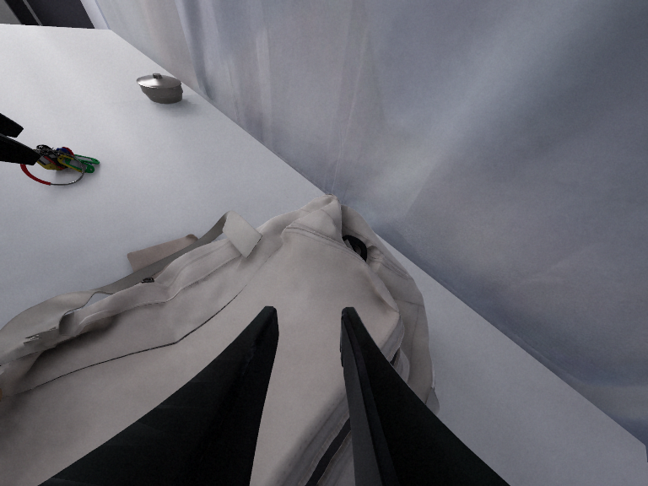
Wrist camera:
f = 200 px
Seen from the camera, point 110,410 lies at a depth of 0.143 m.
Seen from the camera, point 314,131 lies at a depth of 0.524 m.
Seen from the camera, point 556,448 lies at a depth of 0.285 m.
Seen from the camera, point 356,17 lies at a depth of 0.332 m.
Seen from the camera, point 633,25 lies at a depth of 0.184 m.
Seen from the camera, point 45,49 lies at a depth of 0.871 m.
